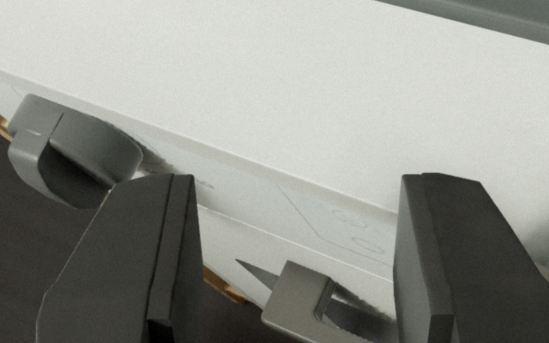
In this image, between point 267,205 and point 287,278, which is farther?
point 287,278

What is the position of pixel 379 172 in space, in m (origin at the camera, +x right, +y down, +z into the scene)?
(0.021, 0.000, 0.178)

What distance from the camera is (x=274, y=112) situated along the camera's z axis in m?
0.19

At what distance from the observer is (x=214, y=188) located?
0.29m

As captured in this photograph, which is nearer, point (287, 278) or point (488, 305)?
point (488, 305)

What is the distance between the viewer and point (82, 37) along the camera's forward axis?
0.21 metres

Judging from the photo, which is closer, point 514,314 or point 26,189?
point 514,314

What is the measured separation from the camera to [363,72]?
7.40 inches

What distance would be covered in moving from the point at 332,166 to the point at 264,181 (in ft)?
0.22

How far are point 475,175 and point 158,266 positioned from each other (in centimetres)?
7.7

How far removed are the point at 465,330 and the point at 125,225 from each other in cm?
4.8

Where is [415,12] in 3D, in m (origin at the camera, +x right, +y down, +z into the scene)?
(0.030, -0.033, 0.190)

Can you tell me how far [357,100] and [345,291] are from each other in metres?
0.20

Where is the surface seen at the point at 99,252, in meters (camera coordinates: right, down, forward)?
(-0.023, 0.011, 0.120)

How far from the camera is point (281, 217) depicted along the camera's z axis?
0.934 feet

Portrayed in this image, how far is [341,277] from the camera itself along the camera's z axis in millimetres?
341

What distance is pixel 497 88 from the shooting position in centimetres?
17.8

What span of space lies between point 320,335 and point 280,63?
0.17m

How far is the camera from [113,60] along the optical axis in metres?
0.21

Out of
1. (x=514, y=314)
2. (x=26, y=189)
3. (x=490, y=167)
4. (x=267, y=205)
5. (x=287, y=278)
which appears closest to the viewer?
(x=514, y=314)

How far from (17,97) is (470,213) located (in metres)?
0.21

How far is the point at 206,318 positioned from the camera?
30.86 inches

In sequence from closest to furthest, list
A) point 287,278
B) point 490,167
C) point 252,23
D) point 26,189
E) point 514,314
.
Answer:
point 514,314, point 490,167, point 252,23, point 287,278, point 26,189
